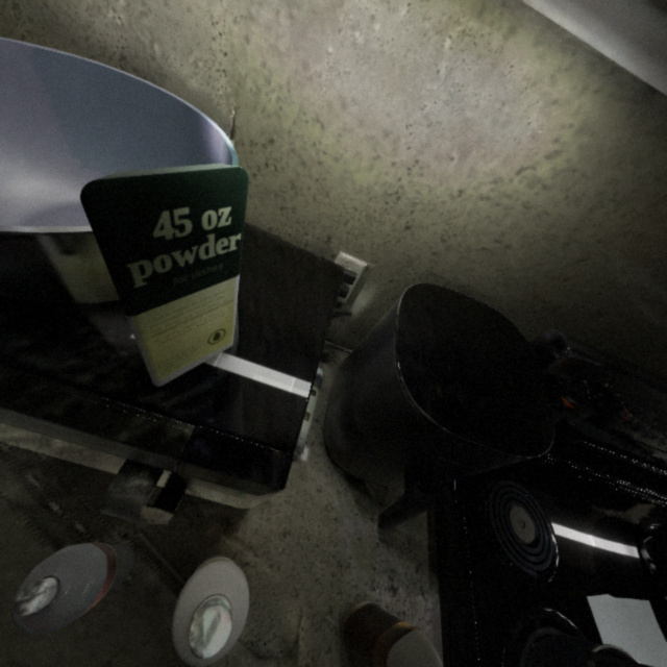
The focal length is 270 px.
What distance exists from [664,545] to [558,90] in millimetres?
872

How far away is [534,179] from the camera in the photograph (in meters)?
0.344

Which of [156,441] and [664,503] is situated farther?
[664,503]

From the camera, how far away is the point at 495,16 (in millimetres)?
252

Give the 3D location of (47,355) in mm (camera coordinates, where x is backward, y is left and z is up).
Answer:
(-224, 241, -19)

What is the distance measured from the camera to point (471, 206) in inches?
15.03

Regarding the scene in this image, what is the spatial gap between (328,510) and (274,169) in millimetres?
569

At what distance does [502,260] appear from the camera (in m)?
0.433

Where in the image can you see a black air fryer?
(411, 427)

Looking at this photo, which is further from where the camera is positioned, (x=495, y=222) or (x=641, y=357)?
(x=641, y=357)

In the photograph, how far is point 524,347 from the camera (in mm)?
440

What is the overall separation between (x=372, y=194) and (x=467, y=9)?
0.187 m

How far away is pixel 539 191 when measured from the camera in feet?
1.155

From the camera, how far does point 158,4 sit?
0.288 m

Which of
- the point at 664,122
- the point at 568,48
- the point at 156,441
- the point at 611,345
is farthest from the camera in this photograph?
the point at 611,345

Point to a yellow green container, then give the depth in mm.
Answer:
(174, 286), 163 mm

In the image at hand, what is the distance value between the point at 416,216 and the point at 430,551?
1.943 feet

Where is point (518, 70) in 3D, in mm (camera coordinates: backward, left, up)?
(-275, -191, 272)

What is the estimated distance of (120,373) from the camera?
235 mm
